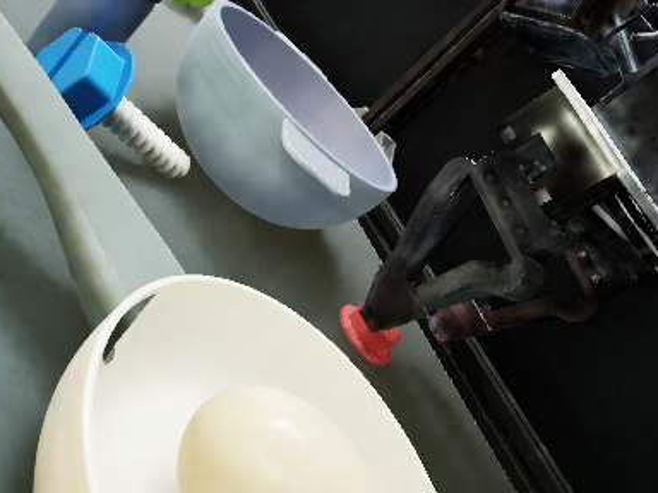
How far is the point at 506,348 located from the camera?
36.2cm

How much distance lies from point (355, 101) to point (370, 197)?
0.219m

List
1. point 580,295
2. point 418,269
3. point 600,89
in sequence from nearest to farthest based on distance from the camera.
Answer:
point 418,269, point 580,295, point 600,89

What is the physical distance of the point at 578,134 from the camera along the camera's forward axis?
186mm

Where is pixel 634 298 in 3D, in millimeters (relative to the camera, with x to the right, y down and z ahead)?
(159, 27, 326)

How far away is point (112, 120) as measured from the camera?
216mm

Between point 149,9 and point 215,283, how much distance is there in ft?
0.378

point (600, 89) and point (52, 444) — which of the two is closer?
point (52, 444)

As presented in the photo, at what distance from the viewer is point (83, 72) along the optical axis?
0.190 metres

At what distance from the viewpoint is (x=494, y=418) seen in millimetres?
338

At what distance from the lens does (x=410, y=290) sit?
9.46 inches

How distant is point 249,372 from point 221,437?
0.210 feet

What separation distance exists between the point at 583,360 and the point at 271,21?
0.386 meters

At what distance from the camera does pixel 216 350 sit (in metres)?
0.186

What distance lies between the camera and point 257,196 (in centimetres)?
26.4

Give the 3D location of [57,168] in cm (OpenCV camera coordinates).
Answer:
(-6.5, -1.9, 14.6)

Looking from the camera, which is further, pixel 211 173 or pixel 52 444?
pixel 211 173
